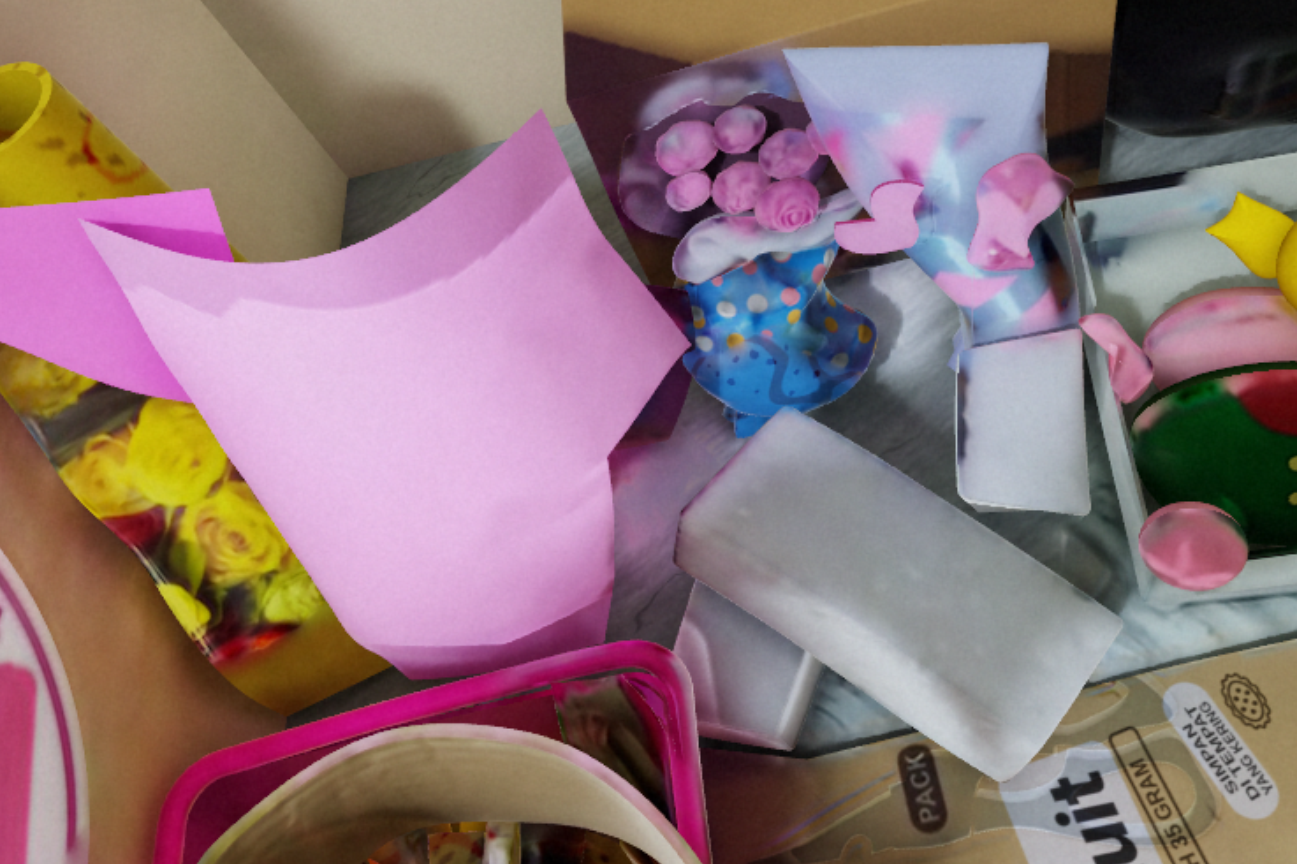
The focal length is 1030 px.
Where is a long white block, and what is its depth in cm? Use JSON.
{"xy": [931, 592], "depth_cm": 41.6}
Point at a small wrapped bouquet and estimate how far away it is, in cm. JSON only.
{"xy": [715, 161], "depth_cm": 47.4}
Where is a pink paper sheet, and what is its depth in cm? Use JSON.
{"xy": [351, 400], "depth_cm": 32.6}
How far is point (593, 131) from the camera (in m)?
0.462
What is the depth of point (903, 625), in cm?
40.7
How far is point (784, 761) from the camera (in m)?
0.457
